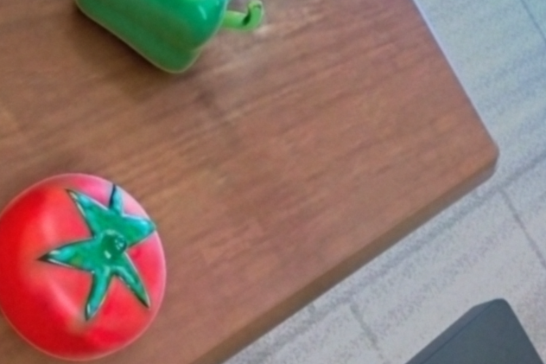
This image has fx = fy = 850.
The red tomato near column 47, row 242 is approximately 5.6cm in width.
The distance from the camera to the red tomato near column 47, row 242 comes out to 25.0cm.
